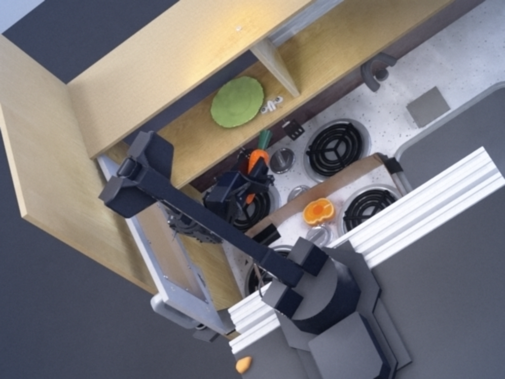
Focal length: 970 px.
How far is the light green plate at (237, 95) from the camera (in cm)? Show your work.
Physical span ≈ 9.9 cm
Edge pixels: (214, 120), (260, 84)
Apparent span = sqrt((260 - 214)^2 + (120 - 84)^2) = 58 px
Depth = focal length * physical span / apparent span = 970 * 9.9 / 58 = 165.6 cm
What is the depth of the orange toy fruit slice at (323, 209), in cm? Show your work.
Physical span ≈ 6.2 cm
Edge pixels: (303, 218), (334, 205)
Apparent span = sqrt((334 - 303)^2 + (218 - 205)^2) = 34 px
Depth = focal length * physical span / apparent span = 970 * 6.2 / 34 = 176.9 cm
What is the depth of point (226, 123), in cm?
163.1
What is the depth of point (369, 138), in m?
1.776
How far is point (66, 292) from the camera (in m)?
2.866
